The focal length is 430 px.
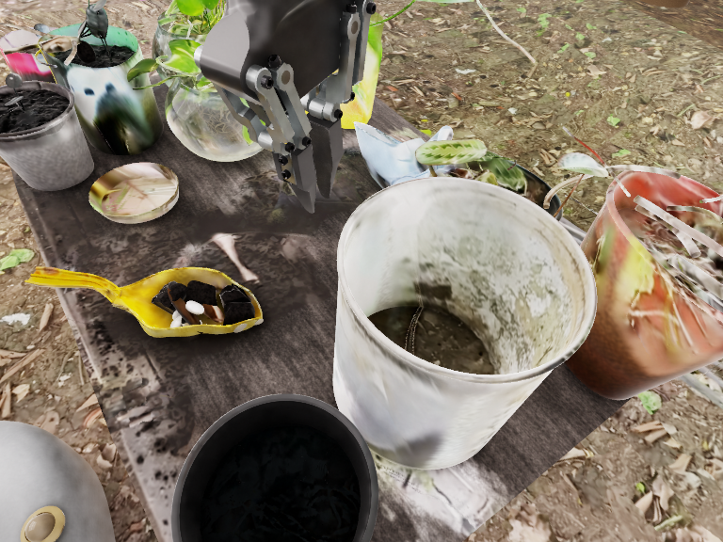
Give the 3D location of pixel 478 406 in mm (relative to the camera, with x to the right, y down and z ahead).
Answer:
(77, 88, 279)

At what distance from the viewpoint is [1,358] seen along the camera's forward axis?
1169mm

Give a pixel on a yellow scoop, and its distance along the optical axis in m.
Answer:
(48,277), 0.459 m

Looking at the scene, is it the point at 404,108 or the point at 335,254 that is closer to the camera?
the point at 335,254

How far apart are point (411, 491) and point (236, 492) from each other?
0.157m

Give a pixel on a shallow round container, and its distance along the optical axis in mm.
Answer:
(117, 189), 607 mm

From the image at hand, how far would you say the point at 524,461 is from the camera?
16.39 inches

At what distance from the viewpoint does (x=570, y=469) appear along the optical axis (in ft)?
3.556

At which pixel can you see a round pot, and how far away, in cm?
(39, 141), 53.2 cm

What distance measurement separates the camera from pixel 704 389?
1.221 m

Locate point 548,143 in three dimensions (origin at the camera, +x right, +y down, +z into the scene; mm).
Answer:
(866, -591, 1977)

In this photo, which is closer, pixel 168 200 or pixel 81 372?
pixel 168 200

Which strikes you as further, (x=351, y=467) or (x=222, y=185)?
(x=222, y=185)

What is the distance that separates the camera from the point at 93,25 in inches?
22.33

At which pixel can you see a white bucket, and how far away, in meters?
(506, 278), 0.402 meters

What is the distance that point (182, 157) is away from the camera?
665 millimetres

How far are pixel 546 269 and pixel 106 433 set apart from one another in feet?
3.748

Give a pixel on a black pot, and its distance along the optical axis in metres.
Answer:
(286, 410), 0.356 metres

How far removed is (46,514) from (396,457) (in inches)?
26.49

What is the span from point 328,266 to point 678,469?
1139mm

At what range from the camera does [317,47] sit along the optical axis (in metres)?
0.203

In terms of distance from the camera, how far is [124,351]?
18.05 inches
